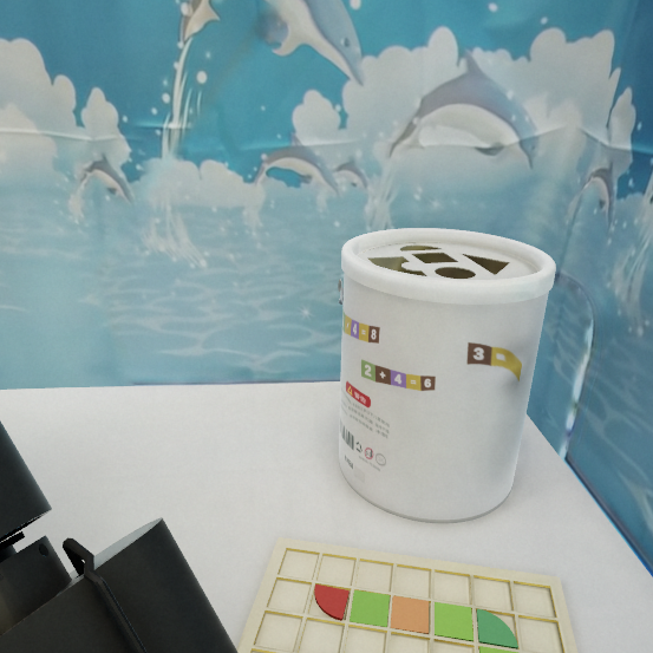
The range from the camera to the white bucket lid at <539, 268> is 0.445 meters.
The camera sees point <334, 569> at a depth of 0.412 meters.
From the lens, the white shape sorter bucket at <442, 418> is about 0.419 meters away.
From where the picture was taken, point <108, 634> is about 0.146 meters away.
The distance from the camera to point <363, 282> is 0.415 meters.
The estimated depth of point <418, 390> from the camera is 0.414 meters.
